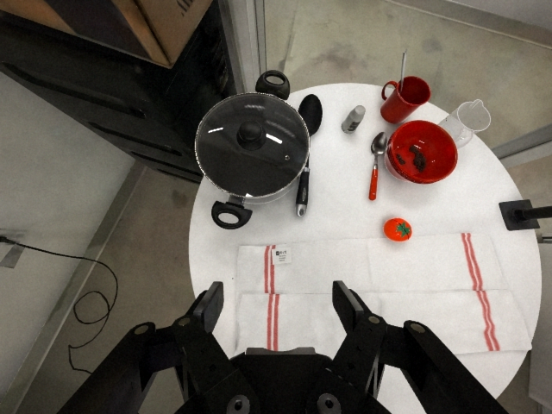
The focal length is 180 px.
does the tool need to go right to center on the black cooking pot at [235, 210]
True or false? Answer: False
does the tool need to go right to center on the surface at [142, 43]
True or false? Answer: False
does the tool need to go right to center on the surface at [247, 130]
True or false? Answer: False
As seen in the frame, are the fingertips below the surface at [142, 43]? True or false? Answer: True
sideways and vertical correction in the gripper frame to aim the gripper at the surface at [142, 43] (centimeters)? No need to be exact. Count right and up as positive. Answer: [-21, 30]
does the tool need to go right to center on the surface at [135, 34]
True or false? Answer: False
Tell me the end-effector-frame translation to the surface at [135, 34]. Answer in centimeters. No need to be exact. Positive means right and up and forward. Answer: [-21, 31, 14]
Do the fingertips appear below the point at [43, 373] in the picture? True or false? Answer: False
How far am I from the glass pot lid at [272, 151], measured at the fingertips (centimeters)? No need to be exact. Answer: 27
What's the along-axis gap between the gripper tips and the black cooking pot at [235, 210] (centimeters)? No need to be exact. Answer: 21
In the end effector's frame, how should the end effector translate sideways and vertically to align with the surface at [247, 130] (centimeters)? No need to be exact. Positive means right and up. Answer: [-6, 19]
